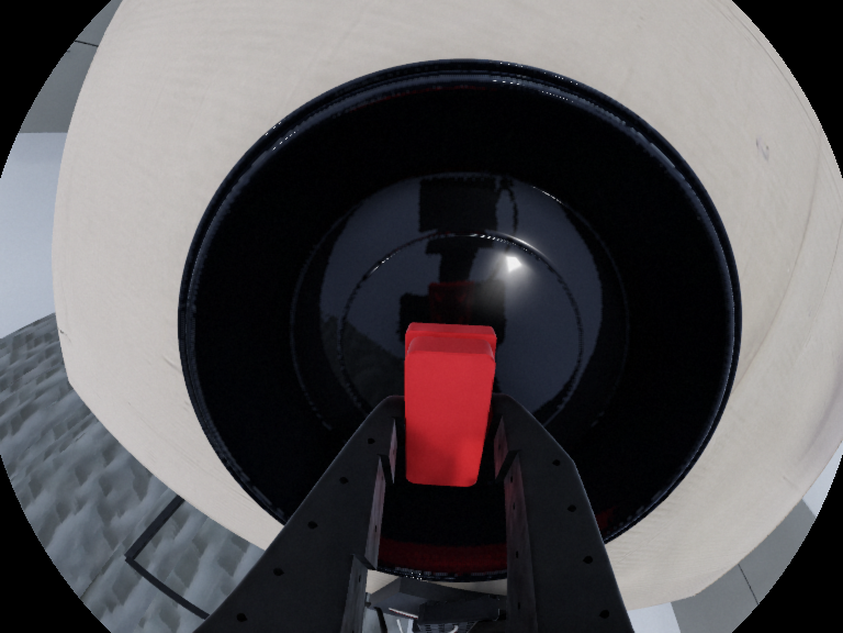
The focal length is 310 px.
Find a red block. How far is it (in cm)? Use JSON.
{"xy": [457, 407], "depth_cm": 5.9}
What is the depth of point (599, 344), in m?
0.089
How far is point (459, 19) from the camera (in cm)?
6.3
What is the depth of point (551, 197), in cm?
7.7
